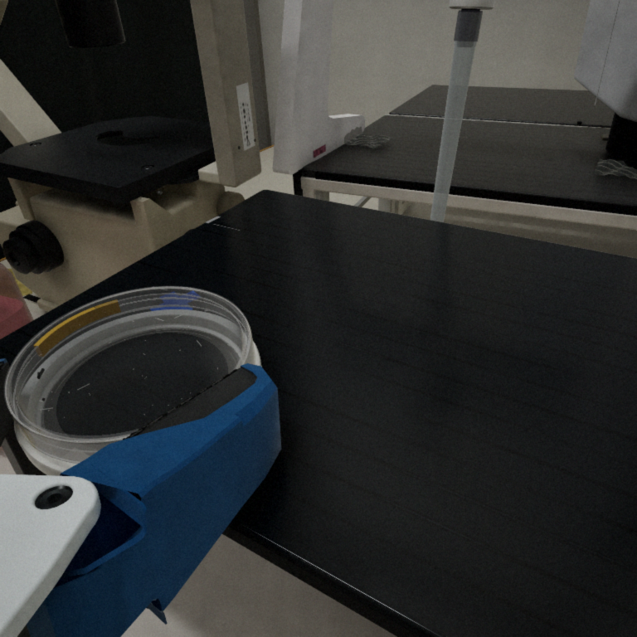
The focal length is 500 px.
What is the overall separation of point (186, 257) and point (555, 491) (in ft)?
0.749

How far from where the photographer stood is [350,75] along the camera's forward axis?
892mm

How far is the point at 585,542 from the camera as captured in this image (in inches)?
5.70

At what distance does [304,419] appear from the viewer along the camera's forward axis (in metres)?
0.189

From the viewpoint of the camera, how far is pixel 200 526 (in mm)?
128

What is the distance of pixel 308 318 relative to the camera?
0.243 metres

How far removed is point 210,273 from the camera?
28.4cm

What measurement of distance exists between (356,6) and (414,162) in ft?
1.806

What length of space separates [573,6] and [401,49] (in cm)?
25.4

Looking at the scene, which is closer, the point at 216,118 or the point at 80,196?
the point at 216,118

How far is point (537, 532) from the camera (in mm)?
148

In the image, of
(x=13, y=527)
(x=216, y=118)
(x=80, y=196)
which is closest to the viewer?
(x=13, y=527)

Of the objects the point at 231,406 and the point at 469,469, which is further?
the point at 469,469

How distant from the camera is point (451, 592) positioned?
0.135m

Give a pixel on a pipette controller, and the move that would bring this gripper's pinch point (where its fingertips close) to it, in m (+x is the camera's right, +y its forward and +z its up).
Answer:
(466,36), offset (0.161, 0.117, 0.196)

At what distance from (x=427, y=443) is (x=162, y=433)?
9.2cm

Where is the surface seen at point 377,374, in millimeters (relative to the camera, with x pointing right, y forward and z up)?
(25, 208, -23)

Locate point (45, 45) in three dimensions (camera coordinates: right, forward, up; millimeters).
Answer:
(-380, 698, 380)
